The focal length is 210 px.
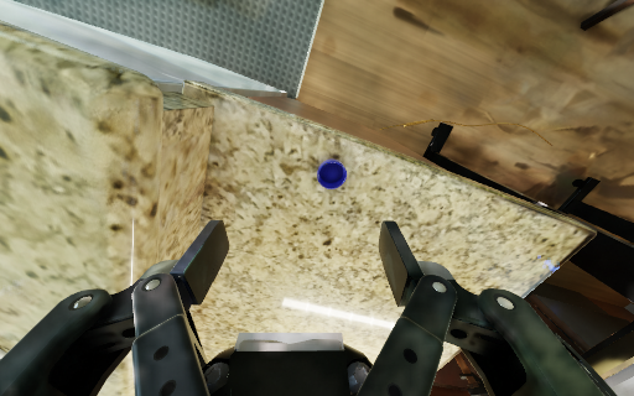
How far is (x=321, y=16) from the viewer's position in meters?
0.824

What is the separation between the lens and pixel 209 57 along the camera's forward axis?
0.880 metres

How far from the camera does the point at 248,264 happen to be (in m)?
0.280

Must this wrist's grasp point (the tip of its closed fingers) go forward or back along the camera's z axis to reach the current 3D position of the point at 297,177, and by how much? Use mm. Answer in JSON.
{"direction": "forward", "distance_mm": 96}

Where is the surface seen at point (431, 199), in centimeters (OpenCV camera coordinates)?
(13.2, 0.2, 23.9)

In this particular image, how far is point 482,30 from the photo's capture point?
33.39 inches

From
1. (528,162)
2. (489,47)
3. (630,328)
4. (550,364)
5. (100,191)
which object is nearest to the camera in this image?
(550,364)

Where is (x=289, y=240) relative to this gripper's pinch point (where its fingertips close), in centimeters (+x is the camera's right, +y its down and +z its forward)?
(-2.8, 4.0, 13.3)

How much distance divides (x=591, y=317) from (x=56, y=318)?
204.5cm

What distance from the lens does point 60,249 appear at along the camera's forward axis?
120mm

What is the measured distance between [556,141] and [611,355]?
1187 millimetres

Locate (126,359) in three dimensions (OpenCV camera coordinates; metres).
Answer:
(-0.161, 0.137, 0.175)

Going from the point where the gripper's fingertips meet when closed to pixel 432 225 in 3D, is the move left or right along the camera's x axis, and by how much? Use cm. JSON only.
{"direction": "right", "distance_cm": 15.0}

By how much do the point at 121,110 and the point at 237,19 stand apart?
1.022m

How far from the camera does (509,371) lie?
0.223ft

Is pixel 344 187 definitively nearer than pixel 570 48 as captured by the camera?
Yes

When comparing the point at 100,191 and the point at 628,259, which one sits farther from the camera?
the point at 628,259

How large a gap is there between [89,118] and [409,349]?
5.72 inches

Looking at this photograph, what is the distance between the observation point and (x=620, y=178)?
1147 mm

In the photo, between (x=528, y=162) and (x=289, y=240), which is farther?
(x=528, y=162)

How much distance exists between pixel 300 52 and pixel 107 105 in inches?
38.39

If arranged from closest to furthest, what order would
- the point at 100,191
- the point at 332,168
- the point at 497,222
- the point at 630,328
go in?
1. the point at 100,191
2. the point at 332,168
3. the point at 497,222
4. the point at 630,328

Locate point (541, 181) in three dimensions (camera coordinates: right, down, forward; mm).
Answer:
(1247, -93, 1149)

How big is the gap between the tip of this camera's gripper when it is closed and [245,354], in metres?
0.079

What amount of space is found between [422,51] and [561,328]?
1487 mm

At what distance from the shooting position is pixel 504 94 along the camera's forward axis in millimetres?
955

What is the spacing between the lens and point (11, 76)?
82mm
